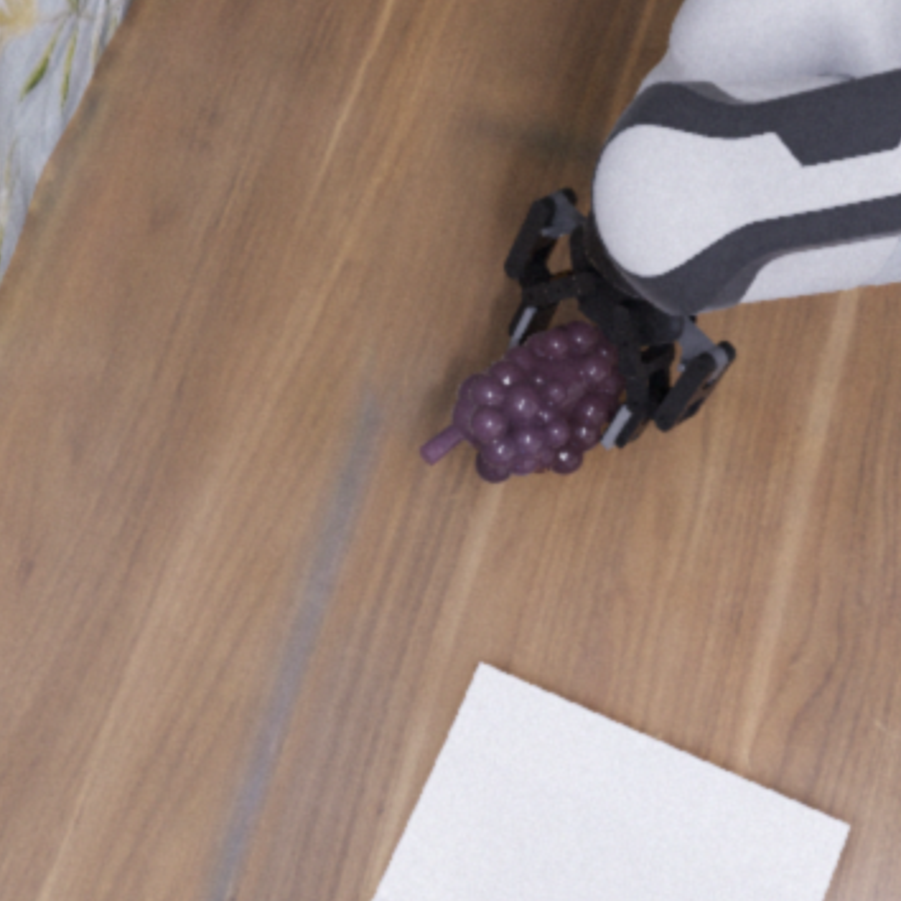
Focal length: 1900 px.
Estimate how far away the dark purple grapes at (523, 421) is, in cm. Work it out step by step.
True size ≈ 10.8 cm
Endpoints: (486, 481), (586, 320)
Size in the image = √((586 − 486)² + (481 − 320)²) = 190 px
Depth = focal length × true size ÷ size in the image = 1900 × 10.8 ÷ 190 = 108.0 cm
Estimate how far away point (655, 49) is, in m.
1.269
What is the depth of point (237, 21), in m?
1.313
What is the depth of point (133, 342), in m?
1.205
